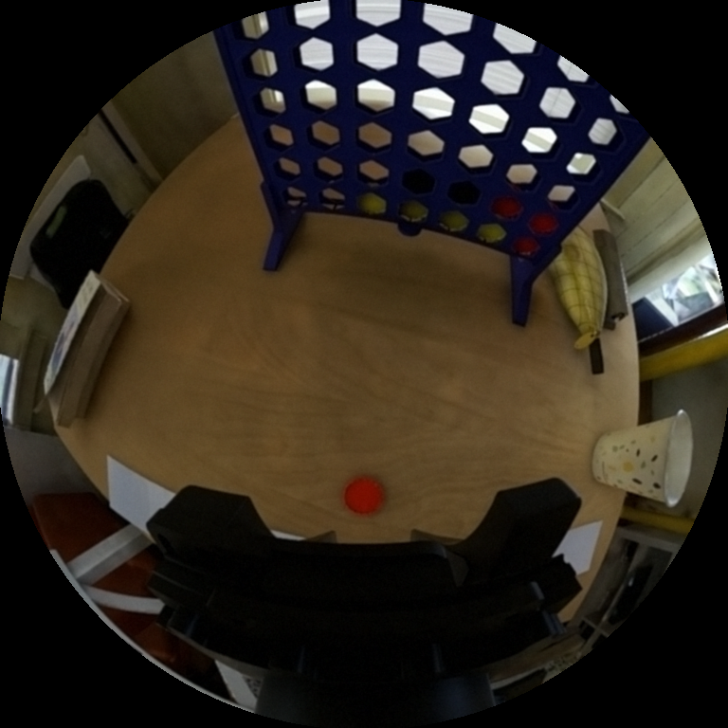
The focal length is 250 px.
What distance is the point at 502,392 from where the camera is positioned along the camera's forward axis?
0.209 meters

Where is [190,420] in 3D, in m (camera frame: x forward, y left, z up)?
(0.203, 0.171, -0.055)

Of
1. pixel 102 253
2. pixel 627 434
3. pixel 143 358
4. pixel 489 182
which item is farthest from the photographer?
pixel 102 253

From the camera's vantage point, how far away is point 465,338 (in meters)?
0.221

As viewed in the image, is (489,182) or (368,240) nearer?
(489,182)

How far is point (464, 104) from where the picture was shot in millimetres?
78

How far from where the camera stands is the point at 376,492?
18.6cm

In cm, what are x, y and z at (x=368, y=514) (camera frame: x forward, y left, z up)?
(18.6, -0.4, -12.6)

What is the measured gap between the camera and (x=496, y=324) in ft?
0.735

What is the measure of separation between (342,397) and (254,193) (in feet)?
0.988

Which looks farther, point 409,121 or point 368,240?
point 368,240

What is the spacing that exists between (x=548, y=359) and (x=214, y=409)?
0.337 m

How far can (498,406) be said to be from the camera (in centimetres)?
20.6

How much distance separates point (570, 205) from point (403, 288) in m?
0.172

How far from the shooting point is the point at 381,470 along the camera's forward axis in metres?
0.195

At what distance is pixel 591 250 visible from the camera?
0.196m

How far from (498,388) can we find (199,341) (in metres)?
0.297
